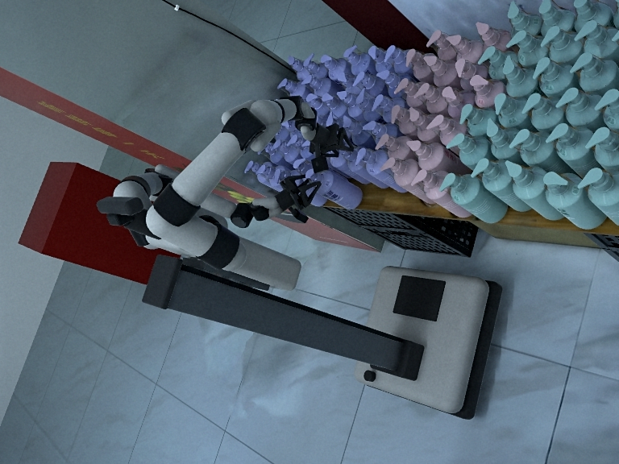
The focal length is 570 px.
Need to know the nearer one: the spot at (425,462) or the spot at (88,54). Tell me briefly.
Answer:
Looks like the spot at (88,54).
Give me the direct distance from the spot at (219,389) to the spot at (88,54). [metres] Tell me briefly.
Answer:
roughly 1.98 m
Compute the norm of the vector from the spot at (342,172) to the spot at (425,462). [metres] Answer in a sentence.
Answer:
My estimate is 1.11 m.
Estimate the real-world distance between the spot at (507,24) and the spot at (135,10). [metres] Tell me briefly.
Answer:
approx 1.19 m
